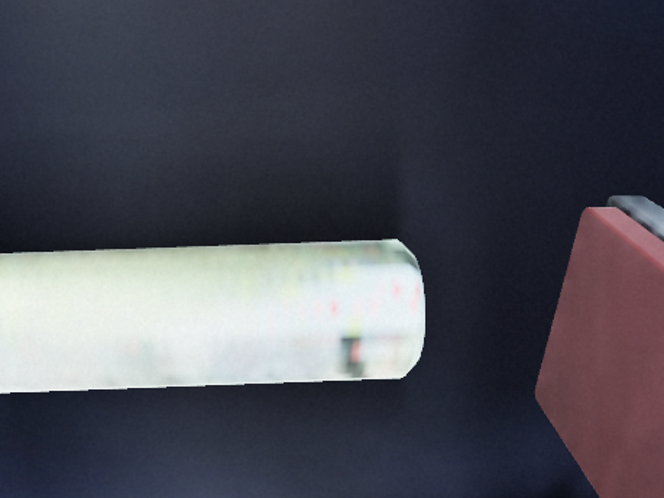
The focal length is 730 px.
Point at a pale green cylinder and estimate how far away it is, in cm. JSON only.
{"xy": [308, 320], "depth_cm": 10.1}
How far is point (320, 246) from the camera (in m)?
0.107
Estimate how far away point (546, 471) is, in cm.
14.2
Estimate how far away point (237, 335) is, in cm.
10.2
